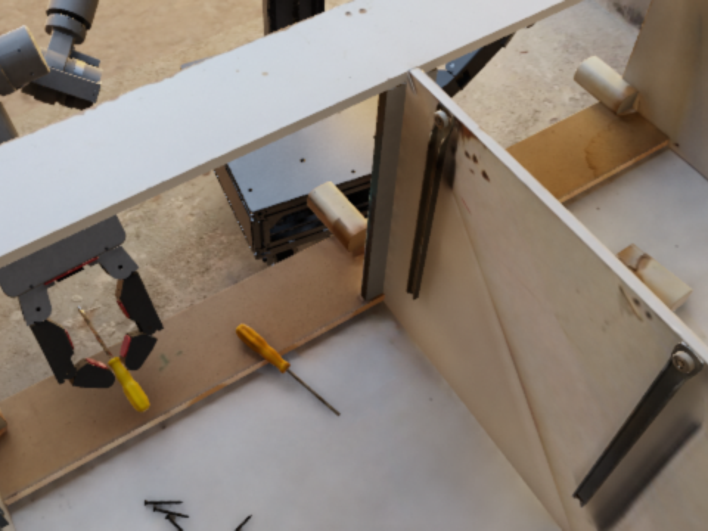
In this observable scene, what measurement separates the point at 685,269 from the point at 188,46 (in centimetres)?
191.7

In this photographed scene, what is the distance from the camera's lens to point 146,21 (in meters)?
2.87

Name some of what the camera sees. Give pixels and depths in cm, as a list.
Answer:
- orange screwdriver (255,344): 125.1 cm
- upright board (385,186): 111.5 cm
- yellow screwdriver (142,403): 115.8 cm
- white panel (93,152): 87.4 cm

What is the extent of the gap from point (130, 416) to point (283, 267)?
0.34 meters

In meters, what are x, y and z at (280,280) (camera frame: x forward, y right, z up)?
(1.347, -0.117, -0.025)

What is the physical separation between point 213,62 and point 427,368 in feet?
1.90

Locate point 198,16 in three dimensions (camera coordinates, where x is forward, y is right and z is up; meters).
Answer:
(2.892, -0.536, 0.856)

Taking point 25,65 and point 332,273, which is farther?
point 332,273

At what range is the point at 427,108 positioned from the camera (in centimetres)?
96.4

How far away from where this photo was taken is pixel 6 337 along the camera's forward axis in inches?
84.33

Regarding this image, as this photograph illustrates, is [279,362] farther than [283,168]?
No

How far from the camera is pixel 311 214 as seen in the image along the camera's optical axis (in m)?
2.08

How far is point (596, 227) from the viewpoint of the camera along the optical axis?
4.791 feet

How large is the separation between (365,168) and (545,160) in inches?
20.79

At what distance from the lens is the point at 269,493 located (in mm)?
1169

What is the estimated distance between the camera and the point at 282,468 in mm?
1191

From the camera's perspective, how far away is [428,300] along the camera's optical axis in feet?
3.95

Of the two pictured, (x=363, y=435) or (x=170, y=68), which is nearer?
(x=363, y=435)
